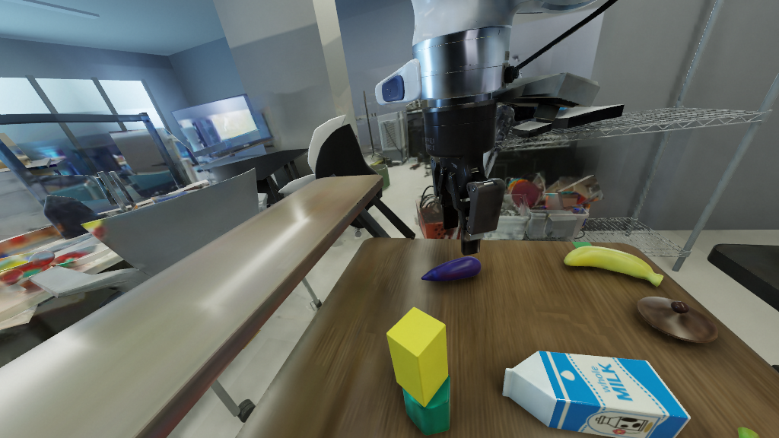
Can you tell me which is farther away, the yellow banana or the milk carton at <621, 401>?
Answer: The yellow banana.
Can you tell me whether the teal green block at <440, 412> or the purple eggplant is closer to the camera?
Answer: The teal green block.
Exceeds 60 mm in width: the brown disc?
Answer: Nope.
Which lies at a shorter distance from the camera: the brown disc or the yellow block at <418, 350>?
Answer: The yellow block.
